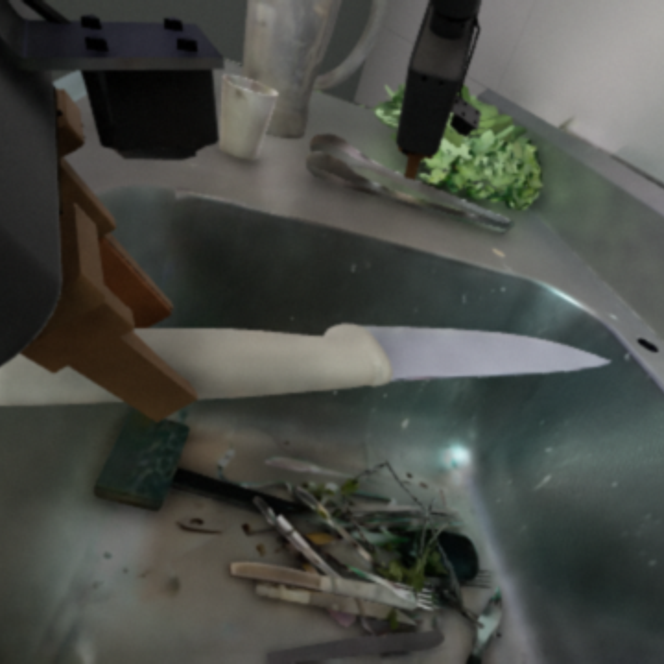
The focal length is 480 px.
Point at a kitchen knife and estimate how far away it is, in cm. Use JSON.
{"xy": [279, 356], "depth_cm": 16.3}
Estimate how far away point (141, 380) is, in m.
0.125
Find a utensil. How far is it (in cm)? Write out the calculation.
Pixel: (379, 611)
Endpoints: (258, 584), (416, 623)
Apparent size = √((416 - 258)² + (623 - 584)²) = 163 px
Real size ≈ 16.2 cm
Depth = focal length · real size / apparent size = 480 · 16.2 / 163 = 47.7 cm
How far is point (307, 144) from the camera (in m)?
0.695
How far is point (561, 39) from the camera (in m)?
0.850
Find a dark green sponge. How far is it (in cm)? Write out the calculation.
Pixel: (157, 447)
Endpoints: (111, 451), (174, 472)
Apparent size = √((174 - 111)² + (472 - 451)²) = 66 px
Real size ≈ 6.7 cm
Depth = focal length · real size / apparent size = 480 · 6.7 / 66 = 48.7 cm
